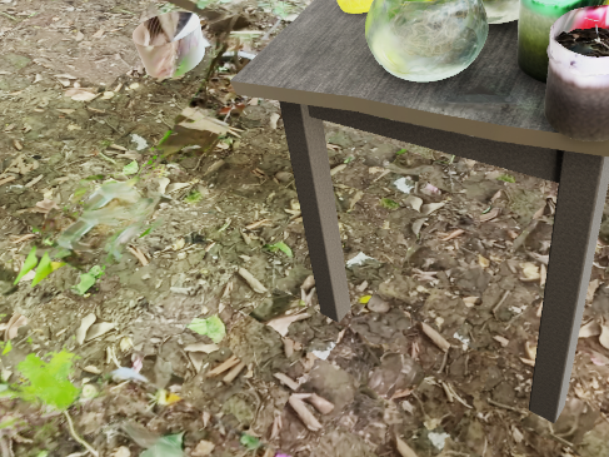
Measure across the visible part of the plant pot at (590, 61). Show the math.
Real span ≈ 15.8 cm
Edges: (588, 141), (604, 5)
Apparent span = √((604 - 588)² + (141 - 5)²) = 137 px
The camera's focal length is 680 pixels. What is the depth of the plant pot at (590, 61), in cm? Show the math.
Depth = focal length · real span / apparent span = 680 · 15.8 / 137 = 78.4 cm
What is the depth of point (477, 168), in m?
1.774
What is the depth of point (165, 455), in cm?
131.1
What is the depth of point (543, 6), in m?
0.817
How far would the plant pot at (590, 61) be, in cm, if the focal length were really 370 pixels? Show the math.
Depth = focal length · real span / apparent span = 370 · 15.8 / 137 = 42.7 cm
